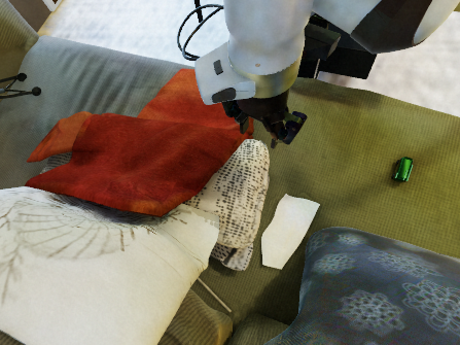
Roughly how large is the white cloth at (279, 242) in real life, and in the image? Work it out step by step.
Physical size ≈ 18.2 cm
Edges: (267, 266), (302, 198)
Size in pixels = √((302 - 267)² + (266 - 198)²) = 76 px
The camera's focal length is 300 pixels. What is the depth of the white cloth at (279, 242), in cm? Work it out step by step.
Depth = focal length × physical size / size in pixels = 300 × 18.2 / 76 = 71.8 cm
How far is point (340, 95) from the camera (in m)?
0.78
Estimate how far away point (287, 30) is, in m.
0.29
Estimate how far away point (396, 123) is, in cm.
72.6
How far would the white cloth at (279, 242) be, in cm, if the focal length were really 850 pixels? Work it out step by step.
Depth = focal length × physical size / size in pixels = 850 × 18.2 / 76 = 203.6 cm
